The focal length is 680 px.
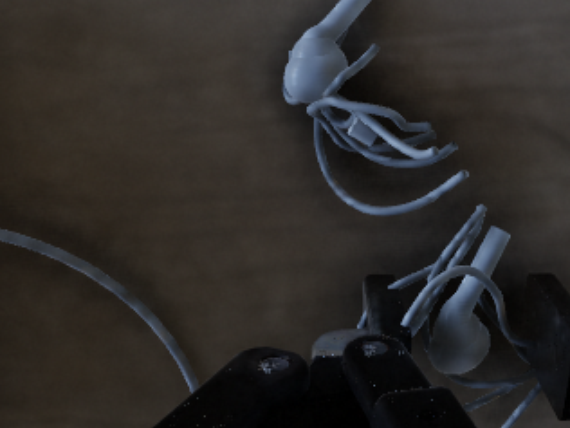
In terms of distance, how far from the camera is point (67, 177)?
0.562ft

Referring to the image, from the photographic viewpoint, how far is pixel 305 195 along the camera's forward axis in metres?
0.168

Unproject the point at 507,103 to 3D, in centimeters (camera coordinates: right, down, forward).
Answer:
(5.4, -2.6, 15.7)

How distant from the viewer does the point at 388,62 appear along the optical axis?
0.513 ft

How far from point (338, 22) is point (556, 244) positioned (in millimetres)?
80

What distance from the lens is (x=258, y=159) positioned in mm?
166

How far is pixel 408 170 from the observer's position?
0.164 metres

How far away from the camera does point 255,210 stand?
0.170m

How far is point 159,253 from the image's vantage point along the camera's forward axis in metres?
0.175

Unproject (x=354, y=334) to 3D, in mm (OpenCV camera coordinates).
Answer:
(14, 25, 139)

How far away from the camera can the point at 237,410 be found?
10.4 centimetres
